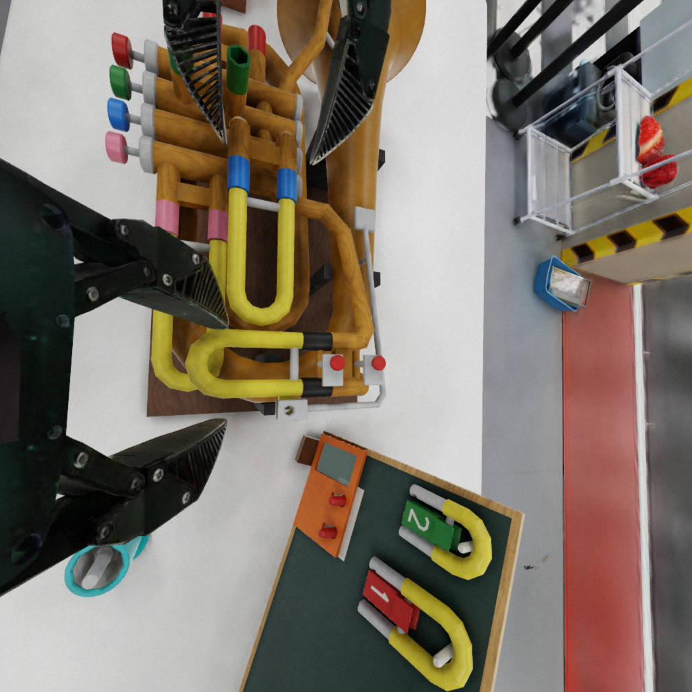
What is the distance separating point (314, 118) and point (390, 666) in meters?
0.581

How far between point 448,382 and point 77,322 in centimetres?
45.2

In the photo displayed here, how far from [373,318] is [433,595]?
219 millimetres

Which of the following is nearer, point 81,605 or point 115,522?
point 115,522

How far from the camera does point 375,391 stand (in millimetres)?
411

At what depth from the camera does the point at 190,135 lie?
0.220m

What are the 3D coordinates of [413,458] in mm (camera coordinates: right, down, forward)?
(95, 156, 427)

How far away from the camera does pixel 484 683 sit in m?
0.198

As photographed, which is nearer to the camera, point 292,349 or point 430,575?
point 292,349

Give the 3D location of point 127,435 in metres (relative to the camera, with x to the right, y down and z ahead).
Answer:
(-0.215, 0.088, 0.300)

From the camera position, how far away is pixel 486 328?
62.71 inches

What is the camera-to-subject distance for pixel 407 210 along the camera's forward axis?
1.490 feet

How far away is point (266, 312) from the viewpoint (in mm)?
211

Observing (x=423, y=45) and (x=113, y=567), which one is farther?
(x=423, y=45)

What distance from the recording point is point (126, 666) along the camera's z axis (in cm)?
28.7

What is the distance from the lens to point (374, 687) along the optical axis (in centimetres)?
23.7

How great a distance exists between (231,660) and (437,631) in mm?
243

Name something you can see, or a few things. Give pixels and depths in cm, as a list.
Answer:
- yellow u-shaped tube [229, 335]: 19.9 cm
- rack [550, 208]: 156.8 cm
- red tag [380, 588]: 25.1 cm
- orange panel [316, 512]: 32.5 cm
